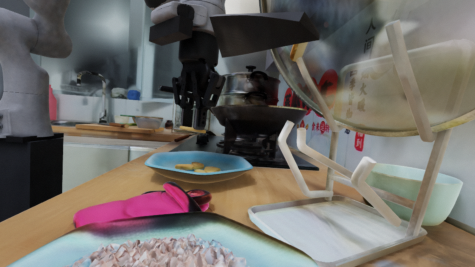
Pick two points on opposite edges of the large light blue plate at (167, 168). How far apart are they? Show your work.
Physical span ≈ 18.3 cm
Edge pixels: (148, 167), (253, 167)
Span in the image = 253 - 148 = 105 px
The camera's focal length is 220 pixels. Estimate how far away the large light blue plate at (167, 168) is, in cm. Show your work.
Depth = focal length · physical span / span in the image = 220 · 18.3 / 105 = 38.3 cm
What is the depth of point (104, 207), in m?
0.243
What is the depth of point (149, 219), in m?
0.204
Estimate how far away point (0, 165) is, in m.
0.686
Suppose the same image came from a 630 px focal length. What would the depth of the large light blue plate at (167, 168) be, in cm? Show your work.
Depth = focal length · physical span / span in the image = 630 · 18.3 / 105 = 109.8 cm
